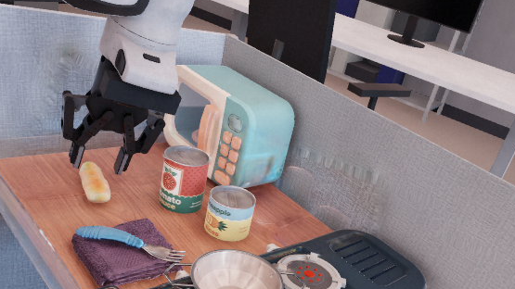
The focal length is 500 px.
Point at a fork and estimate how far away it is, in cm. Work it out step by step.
Pixel: (100, 230)
Endpoints: (79, 227), (180, 256)
Span in pixels = √((180 − 79)² + (256 − 227)²) = 105 px
Physical span ≈ 12.8 cm
Depth = focal length × physical span / span in pixels = 500 × 12.8 / 105 = 61.0 cm
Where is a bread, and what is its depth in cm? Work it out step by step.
Pixel: (86, 172)
Endpoints: (82, 186), (104, 179)
Span in pixels = √((104 − 82)² + (186 − 179)²) = 23 px
Physical span ≈ 3.3 cm
Depth = focal length × physical span / span in pixels = 500 × 3.3 / 23 = 71.7 cm
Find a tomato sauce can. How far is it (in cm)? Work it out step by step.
Pixel: (185, 173)
Endpoints: (176, 212), (188, 146)
Span in pixels = √((188 − 176)² + (212 − 146)²) = 67 px
Physical span ≈ 10.3 cm
Depth = focal length × physical span / span in pixels = 500 × 10.3 / 67 = 76.9 cm
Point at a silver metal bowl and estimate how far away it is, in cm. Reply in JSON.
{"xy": [213, 266], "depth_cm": 55.6}
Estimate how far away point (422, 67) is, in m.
2.111
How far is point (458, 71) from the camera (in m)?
2.216
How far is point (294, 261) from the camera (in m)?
0.630
